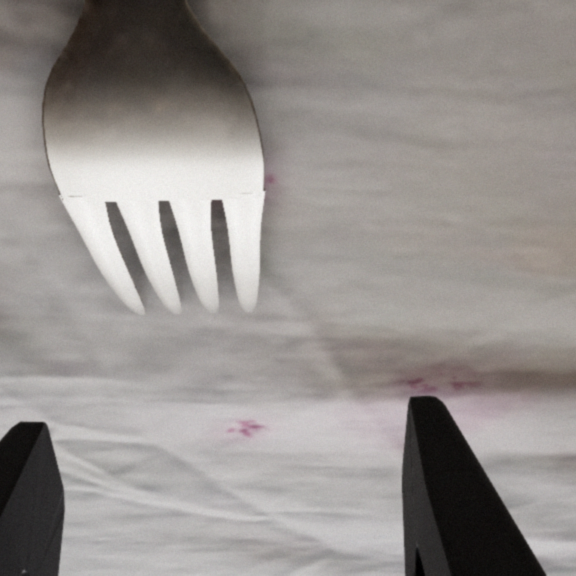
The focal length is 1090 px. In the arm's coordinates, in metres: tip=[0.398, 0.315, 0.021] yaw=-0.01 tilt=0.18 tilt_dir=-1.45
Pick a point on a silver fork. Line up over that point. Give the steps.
Silver fork: pixel (154, 70)
Going straight down, the gripper lands at: (234, 242)
Gap right in the image ≈ -0.007 m
Gap up in the image ≈ 0.029 m
Image right, in the arm's axes = (cos(yaw), sin(yaw)) = (cos(-0.01), sin(-0.01)) = (1.000, -0.010)
Image up, in the arm's axes = (-sin(yaw), cos(yaw)) = (0.010, 1.000)
Move = gap right × image right + gap up × image up = -0.007 × (1.000, -0.010) + 0.029 × (0.010, 1.000) = (-0.007, 0.029) m
Target = tip + move = (0.398, 0.315) + (-0.007, 0.029) = (0.391, 0.344) m
Length of the move = √((-0.007)² + 0.029²) = 0.030 m
Lined up already (within 0.02 m)? 0.030 ≥ 0.02, so no
